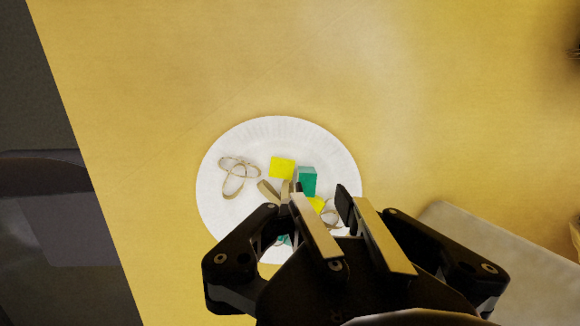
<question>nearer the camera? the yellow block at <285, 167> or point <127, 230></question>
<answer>yellow block at <285, 167></answer>
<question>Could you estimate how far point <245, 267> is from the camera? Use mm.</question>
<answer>71</answer>
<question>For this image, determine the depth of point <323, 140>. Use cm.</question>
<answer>22</answer>
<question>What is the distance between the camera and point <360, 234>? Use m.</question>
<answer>0.10</answer>
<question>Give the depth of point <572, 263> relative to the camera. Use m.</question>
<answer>0.14</answer>
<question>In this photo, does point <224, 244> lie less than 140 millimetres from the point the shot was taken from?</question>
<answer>yes</answer>
